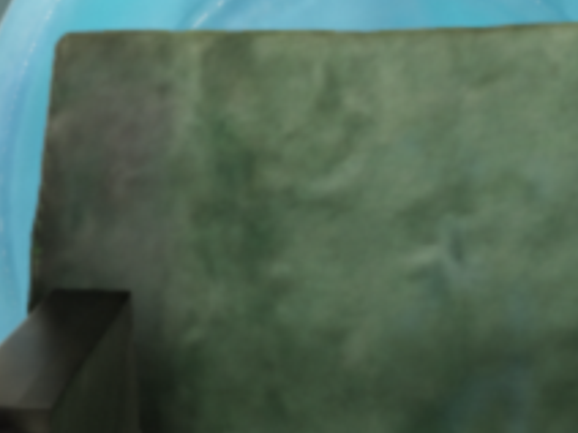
Distance of point (552, 360) from the lens, in cm? Return JSON.
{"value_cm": 7.8}
Checking: how far is point (500, 126) from my camera right now, in cm? Return JSON.
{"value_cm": 7.7}
Tell me the distance from the camera to point (211, 34). Measure in cm. Return JSON.
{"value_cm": 7.8}
What's the distance to point (530, 142) from the camera position, in cm? Return JSON.
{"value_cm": 7.7}
How far is point (437, 328) from me, looking through this camera, in cm? Return JSON.
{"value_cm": 7.8}
Is point (159, 276) less than 3.8 centimetres away from where the picture was taken? Return JSON.
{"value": false}
What depth does the camera see point (211, 306) at, in cm? Return JSON.
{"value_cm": 7.9}
